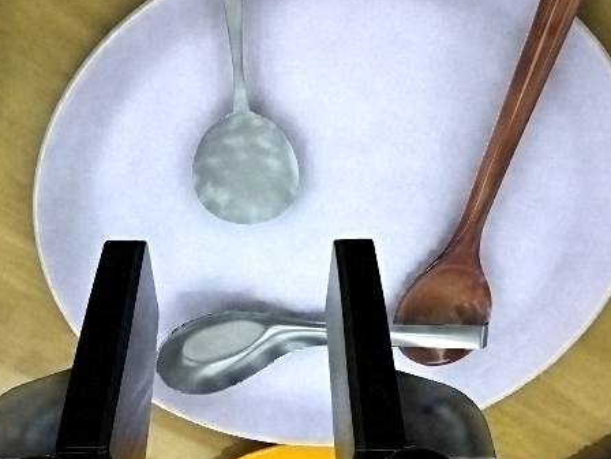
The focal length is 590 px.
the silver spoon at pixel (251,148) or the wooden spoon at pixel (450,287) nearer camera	the silver spoon
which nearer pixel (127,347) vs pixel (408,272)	pixel (127,347)
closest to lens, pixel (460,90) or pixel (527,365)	pixel (460,90)
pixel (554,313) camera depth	285 mm
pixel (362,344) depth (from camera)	86 mm
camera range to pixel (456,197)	256 mm
